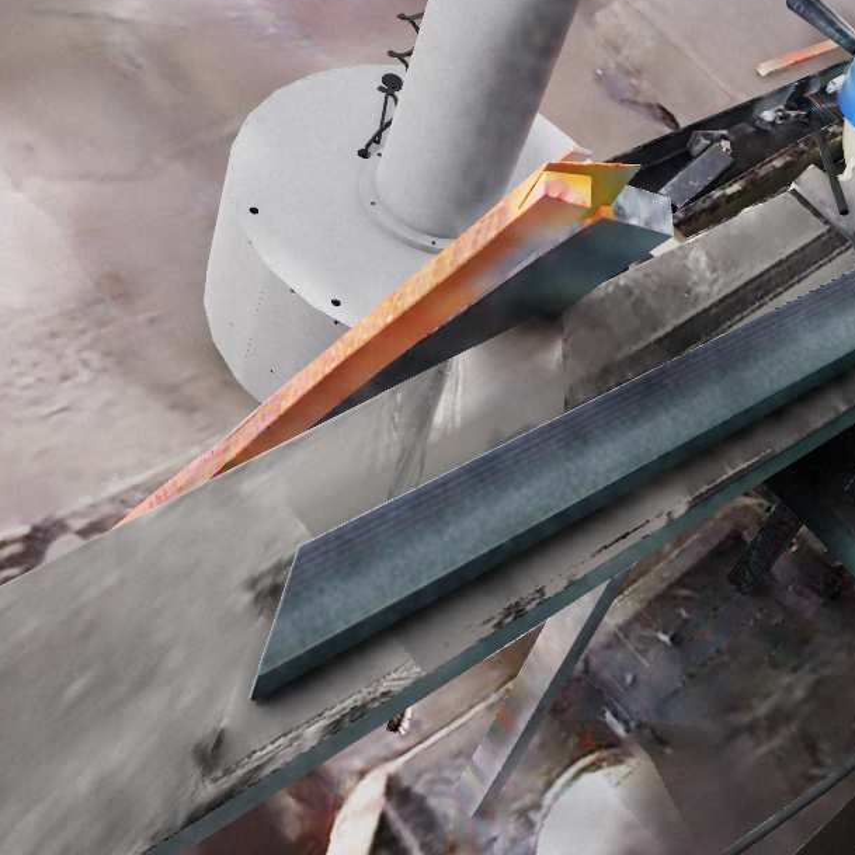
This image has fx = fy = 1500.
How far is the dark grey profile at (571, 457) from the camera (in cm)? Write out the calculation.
Physical span ≈ 5.6 cm
Edges: (550, 419), (599, 507)
Span in pixels = sqrt((599 - 550)^2 + (507 - 419)^2) = 101 px
Distance = focal length * physical span / span in pixels = 1500 * 5.6 / 101 = 83.2 cm
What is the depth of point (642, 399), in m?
0.878
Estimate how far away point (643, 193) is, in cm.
83.7
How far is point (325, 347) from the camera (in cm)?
174.1
